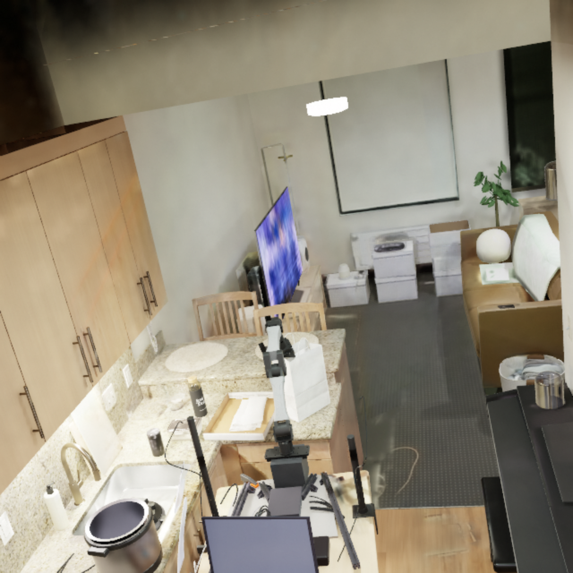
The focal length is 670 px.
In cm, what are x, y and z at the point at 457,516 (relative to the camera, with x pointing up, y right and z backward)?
(-129.7, 96.4, -380.4)

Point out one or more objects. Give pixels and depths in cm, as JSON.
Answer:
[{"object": "cabinet door", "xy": [66, 224], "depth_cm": 276.7}, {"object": "chair", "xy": [204, 301], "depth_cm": 481.4}, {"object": "iced tea bottle", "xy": [199, 413], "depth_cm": 361.8}]

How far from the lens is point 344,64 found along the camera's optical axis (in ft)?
10.179

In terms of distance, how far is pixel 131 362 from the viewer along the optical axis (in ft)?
12.640

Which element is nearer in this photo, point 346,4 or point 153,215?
point 346,4

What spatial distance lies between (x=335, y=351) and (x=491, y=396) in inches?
34.42

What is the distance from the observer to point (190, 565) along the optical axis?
2940 mm

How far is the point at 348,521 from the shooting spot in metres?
2.745

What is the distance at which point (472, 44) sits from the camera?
2979mm

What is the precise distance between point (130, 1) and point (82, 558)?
2483 mm

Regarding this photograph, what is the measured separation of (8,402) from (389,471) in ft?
8.791

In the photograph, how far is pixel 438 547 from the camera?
3607 mm

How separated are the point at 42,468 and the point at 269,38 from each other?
2183 millimetres

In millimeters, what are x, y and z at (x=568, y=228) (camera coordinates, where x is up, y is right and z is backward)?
(254, 1241, -2959)

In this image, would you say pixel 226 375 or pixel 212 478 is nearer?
pixel 212 478

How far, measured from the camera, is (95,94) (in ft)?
11.025

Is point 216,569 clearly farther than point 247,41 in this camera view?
No

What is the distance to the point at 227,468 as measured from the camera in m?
3.491
